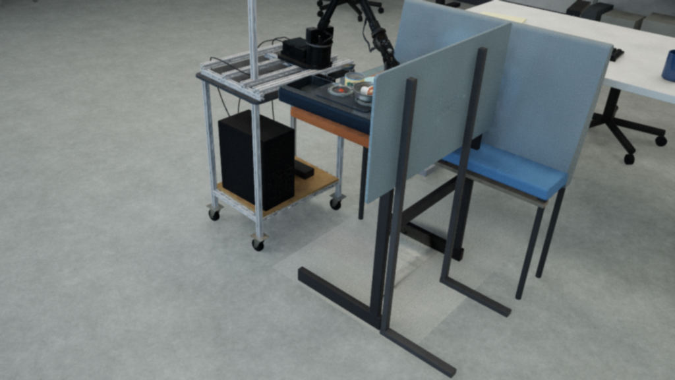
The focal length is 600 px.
| the dark navy toy stove at pixel column 335, row 101 range from camera | 1.8 m |
| range to the spot at pixel column 544, row 111 | 2.0 m |
| estimated depth of the spot at pixel column 417, row 237 | 2.5 m |
| sensor-to-spot at pixel column 262, row 194 distance | 2.3 m |
| measured depth of the spot at pixel column 459, row 168 | 2.0 m |
| the spot at pixel column 383, row 315 range from camera | 2.0 m |
